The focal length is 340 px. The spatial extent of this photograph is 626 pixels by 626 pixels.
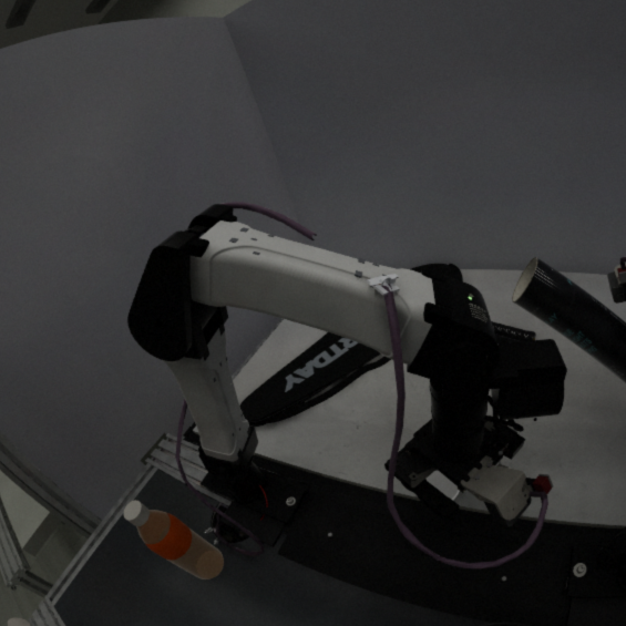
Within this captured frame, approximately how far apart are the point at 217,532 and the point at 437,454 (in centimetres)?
37.2

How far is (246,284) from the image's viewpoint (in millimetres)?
249

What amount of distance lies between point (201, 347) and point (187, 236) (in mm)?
109

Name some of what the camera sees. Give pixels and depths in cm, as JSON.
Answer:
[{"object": "drink bottle", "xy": [152, 527], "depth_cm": 33.1}, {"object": "black shuttlecock tube", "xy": [553, 304], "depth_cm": 34.7}, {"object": "black racket bag", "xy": [291, 387], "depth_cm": 71.8}]

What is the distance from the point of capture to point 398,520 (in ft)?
0.880

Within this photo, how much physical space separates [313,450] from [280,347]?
1.180 ft

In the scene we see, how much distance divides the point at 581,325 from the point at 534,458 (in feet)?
0.730

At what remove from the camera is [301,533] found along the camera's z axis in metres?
0.436

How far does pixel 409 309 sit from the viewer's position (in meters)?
0.227

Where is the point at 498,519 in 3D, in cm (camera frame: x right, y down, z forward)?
(19.1, 20.2, 26.7)

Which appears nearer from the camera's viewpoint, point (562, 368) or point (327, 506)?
point (562, 368)

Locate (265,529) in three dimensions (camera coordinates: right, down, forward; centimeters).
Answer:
(-7.3, 33.4, 45.5)

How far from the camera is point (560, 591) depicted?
0.782ft

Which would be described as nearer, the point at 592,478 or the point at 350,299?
the point at 350,299

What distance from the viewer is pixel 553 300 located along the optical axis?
1.136 ft

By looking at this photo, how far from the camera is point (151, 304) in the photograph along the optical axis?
25.7 centimetres

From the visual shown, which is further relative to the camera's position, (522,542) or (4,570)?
(4,570)

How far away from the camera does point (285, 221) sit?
0.920ft
